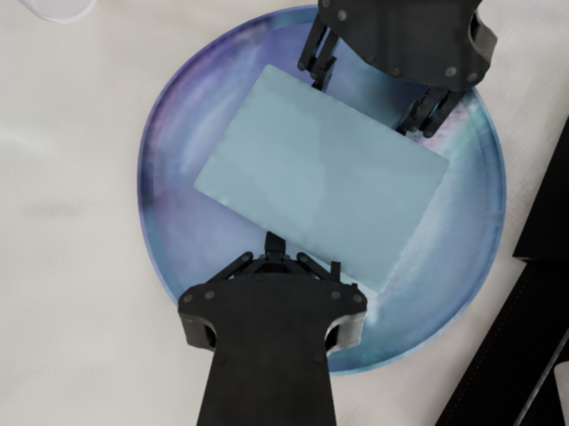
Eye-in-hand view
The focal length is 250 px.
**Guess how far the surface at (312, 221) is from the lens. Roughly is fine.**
16 cm

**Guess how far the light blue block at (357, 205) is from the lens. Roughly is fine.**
16 cm

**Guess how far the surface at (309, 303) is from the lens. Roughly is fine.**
12 cm

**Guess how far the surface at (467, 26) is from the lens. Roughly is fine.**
11 cm

